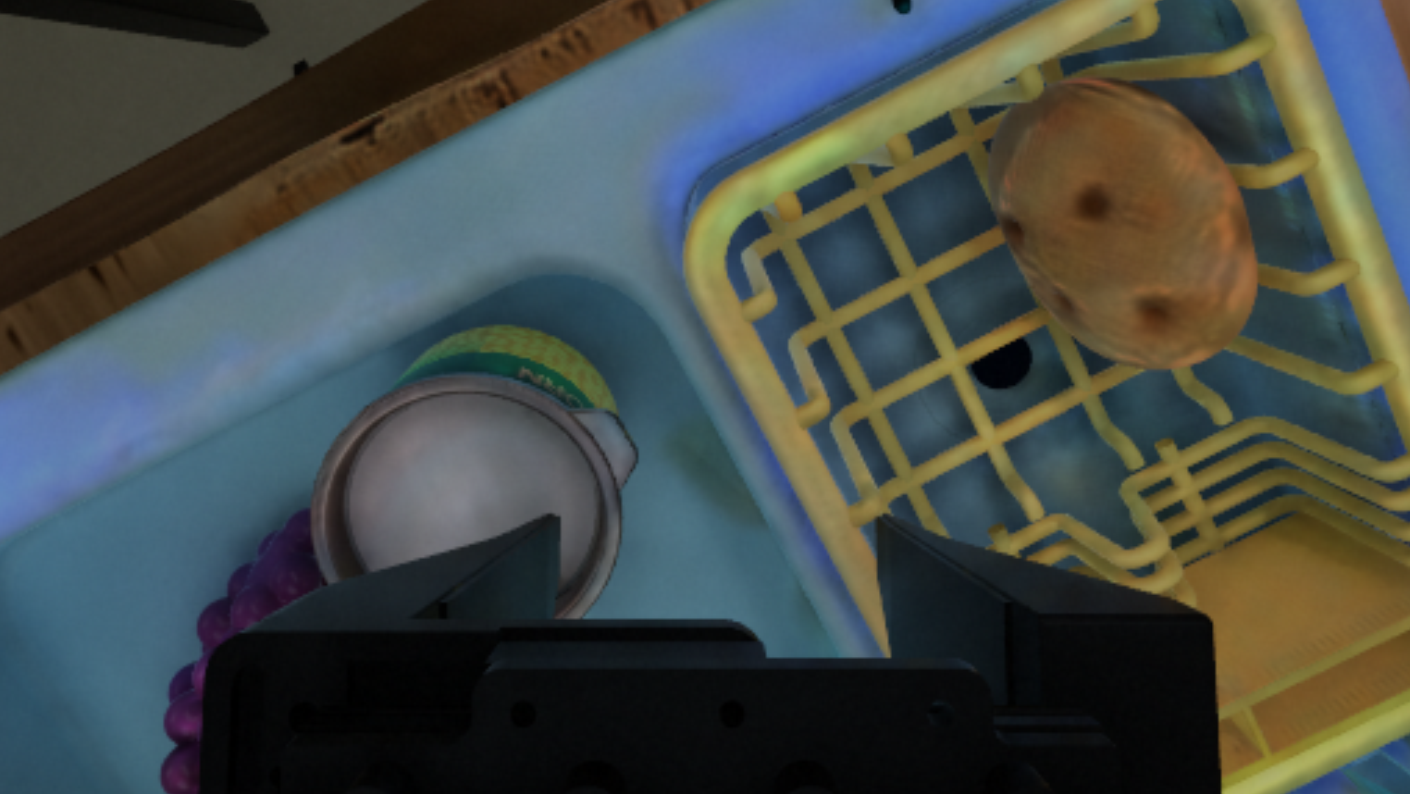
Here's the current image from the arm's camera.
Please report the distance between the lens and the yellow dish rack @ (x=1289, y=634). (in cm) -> 21.5
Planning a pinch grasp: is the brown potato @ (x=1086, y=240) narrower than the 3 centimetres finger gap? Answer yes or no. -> No.
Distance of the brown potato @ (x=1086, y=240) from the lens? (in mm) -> 201
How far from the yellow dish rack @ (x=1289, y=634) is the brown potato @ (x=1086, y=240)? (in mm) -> 105
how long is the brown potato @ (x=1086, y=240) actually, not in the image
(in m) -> 0.069
